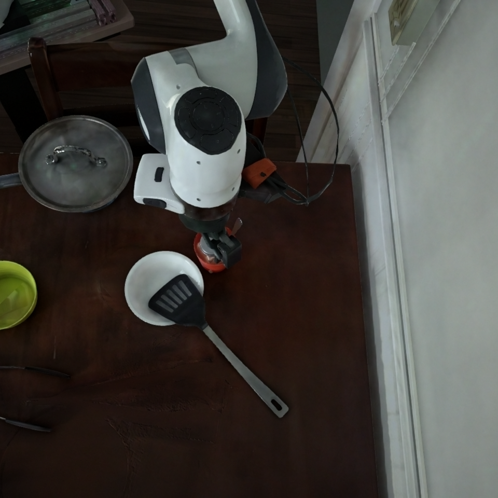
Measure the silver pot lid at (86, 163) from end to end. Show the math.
Actual size ≈ 19.4 cm
Edge pixels: (18, 163), (133, 163)
Size in pixels = 133 − 18 = 115 px
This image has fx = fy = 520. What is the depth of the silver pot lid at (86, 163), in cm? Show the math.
Distance from the camera = focal length × actual size ÷ size in pixels = 520 × 19.4 ÷ 115 = 87.7 cm
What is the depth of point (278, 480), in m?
0.891
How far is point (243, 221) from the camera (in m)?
1.033
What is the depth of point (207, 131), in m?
0.521
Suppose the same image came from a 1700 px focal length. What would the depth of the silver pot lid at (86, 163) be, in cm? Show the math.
Distance from the camera = focal length × actual size ÷ size in pixels = 1700 × 19.4 ÷ 115 = 286.8 cm
